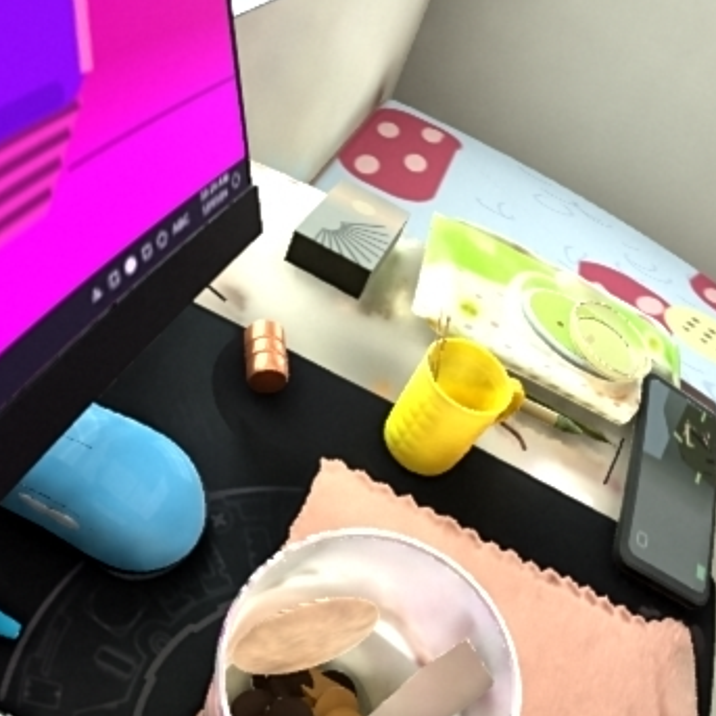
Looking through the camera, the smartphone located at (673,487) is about 386 millimetres away.
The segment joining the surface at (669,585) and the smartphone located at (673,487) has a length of 70 millimetres.
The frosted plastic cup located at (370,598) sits 222 millimetres from the camera.
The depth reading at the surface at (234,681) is 237 millimetres.
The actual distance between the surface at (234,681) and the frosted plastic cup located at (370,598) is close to 72 millimetres.
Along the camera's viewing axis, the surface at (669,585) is 341 millimetres out.
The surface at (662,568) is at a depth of 346 millimetres.
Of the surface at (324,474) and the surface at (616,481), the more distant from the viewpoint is the surface at (616,481).
